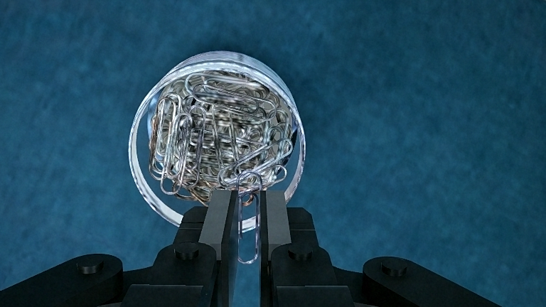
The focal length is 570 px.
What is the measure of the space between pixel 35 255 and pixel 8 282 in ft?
0.06

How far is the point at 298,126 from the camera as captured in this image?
0.18m

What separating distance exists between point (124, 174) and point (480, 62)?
14.4cm

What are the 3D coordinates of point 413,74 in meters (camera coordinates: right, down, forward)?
(0.053, -0.030, 0.217)

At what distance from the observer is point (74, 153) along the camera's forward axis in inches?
8.75

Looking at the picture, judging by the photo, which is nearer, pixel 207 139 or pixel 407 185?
pixel 207 139

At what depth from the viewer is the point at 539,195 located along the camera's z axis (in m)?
0.23

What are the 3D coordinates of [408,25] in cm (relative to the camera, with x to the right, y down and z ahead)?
(5.0, -4.7, 21.2)

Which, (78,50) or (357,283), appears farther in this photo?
(78,50)

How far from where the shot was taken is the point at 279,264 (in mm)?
114

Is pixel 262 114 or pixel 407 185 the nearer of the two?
pixel 262 114

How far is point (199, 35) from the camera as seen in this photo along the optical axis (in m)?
0.21

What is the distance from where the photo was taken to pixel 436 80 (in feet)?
0.72

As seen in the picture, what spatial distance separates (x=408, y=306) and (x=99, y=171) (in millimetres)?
155

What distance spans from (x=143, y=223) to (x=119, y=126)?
0.135 feet

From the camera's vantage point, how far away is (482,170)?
229 mm

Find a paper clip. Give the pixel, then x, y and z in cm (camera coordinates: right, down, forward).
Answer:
[246,193], at (-0.7, 1.1, 16.0)

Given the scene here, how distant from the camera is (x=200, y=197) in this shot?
0.659 feet
